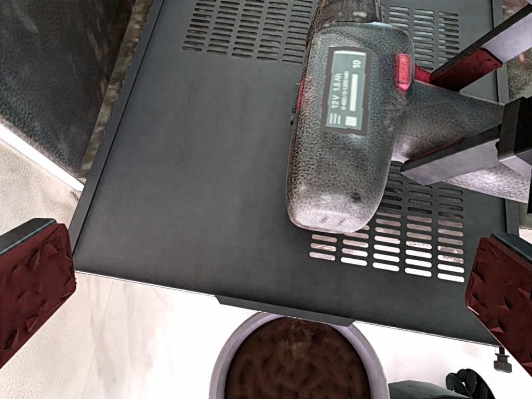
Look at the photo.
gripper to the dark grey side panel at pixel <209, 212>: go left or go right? Left.
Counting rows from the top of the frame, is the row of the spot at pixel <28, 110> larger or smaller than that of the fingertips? Smaller.
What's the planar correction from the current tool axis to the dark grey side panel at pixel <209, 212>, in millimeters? Left by 50 mm / down by 60 mm.
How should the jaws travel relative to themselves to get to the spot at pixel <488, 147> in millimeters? Right by 93 mm / up by 11 mm / forward by 82 mm.
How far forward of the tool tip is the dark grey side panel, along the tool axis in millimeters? 187 mm.
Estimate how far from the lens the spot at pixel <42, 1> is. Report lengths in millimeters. 224 mm.
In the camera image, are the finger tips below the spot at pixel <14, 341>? No.
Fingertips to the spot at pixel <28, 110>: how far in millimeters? 226 mm.
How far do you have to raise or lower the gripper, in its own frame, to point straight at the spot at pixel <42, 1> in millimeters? Up by 88 mm.
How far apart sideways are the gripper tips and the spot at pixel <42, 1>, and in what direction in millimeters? Left by 151 mm.
